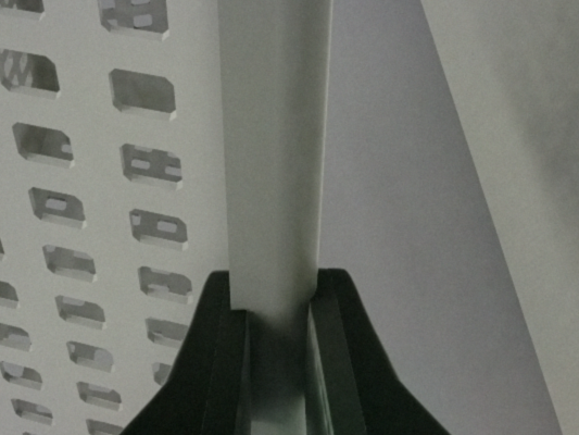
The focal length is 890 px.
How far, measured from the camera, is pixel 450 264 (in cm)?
52.7

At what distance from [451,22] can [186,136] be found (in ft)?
1.588

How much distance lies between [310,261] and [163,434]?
0.027 meters

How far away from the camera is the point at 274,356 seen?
0.106 meters

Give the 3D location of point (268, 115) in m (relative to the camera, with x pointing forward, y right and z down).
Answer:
(0.081, -0.002, -0.009)

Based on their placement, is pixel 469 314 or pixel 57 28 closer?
pixel 57 28

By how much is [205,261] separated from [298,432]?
0.088 feet

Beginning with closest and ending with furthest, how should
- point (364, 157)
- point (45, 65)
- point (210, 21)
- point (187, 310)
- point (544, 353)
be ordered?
point (210, 21) → point (187, 310) → point (45, 65) → point (544, 353) → point (364, 157)

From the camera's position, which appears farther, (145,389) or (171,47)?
(145,389)

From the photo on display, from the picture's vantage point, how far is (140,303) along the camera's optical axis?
124mm

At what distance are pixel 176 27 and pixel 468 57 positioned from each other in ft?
1.556

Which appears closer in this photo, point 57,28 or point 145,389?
point 57,28

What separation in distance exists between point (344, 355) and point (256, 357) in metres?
0.019

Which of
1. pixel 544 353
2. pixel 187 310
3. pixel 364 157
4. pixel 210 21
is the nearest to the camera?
pixel 210 21

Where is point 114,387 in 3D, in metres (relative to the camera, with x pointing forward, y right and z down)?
(0.141, -0.028, 0.027)

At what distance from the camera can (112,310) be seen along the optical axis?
0.415ft

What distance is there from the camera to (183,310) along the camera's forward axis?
0.400 ft

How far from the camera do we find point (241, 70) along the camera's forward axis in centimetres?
7.7

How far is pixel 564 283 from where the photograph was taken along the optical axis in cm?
47.8

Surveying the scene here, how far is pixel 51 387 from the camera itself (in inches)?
5.77

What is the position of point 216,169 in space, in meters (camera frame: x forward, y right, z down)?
(0.102, -0.008, -0.006)

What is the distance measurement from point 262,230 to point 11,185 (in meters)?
0.040

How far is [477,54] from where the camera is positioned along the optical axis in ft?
1.743
